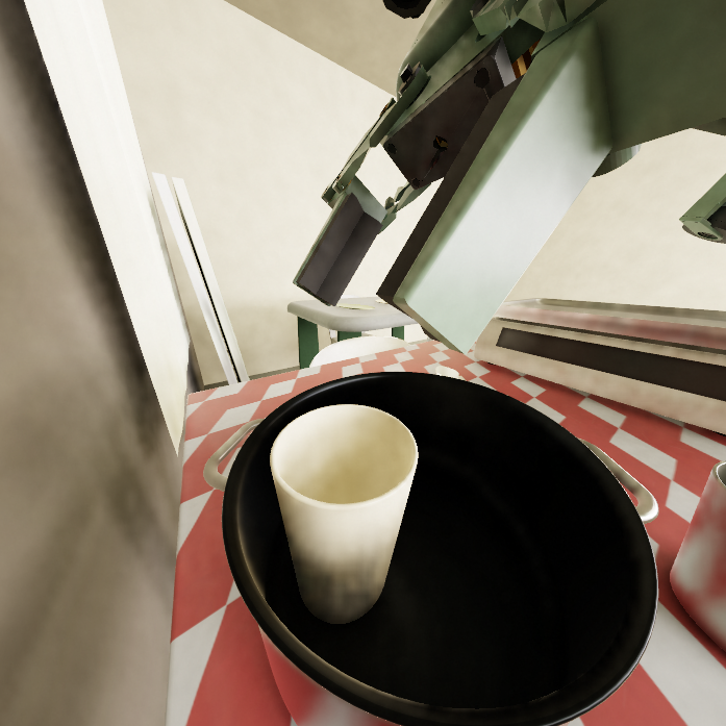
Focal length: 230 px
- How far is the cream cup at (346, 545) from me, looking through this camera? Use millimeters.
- Around 89 mm.
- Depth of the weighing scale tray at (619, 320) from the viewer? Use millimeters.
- Around 282 mm.
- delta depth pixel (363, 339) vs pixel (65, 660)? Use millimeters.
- Around 464 mm.
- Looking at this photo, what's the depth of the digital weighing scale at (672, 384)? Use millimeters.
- Around 248 mm.
